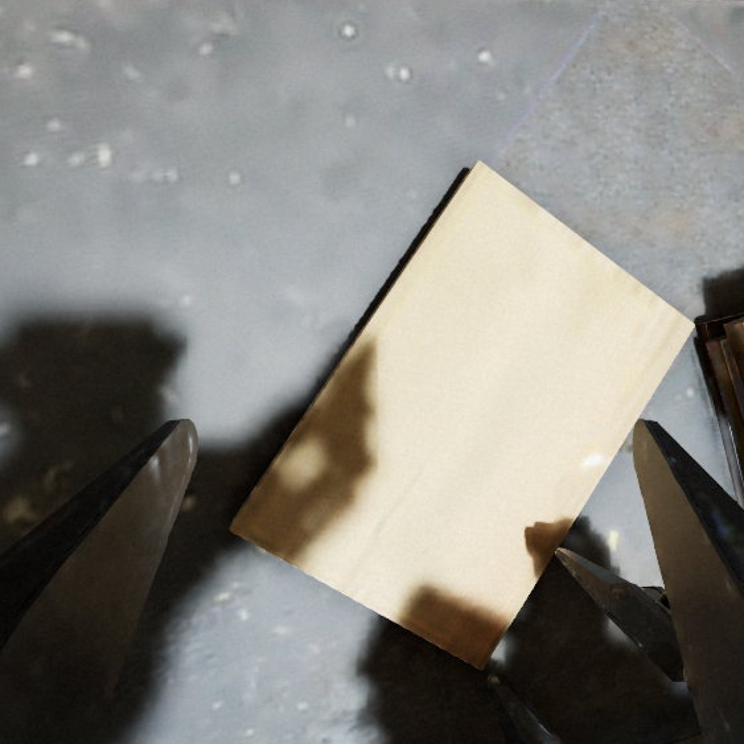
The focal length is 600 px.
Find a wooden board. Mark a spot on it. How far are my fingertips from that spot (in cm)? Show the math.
Where the fingertips would meet: at (414, 420), depth ≈ 9.0 cm
Wooden board: at (439, 479), depth ≈ 23.4 cm
Forward = object depth − fingertip depth = 23.4 − 9.0 = 14.4 cm
Right of the fingertips ≈ 0.0 cm
Down from the fingertips ≈ 4.3 cm
Distance = √(forward² + right² + down²) = √(14.4² + 0.0² + 4.3²) = 15.0 cm
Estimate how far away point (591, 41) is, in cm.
28.3
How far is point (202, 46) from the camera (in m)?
0.239
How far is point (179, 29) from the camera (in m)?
0.237
